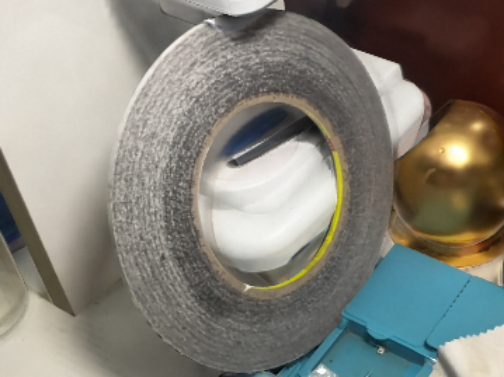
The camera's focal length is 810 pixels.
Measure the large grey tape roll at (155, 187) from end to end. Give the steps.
True span ≈ 14.7 cm
Edge pixels: (219, 369), (280, 10)
Span in the image = sqrt((280 - 219)^2 + (369 - 10)^2) = 364 px
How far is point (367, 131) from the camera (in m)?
0.369
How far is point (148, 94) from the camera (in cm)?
28.7
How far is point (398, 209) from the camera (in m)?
0.394
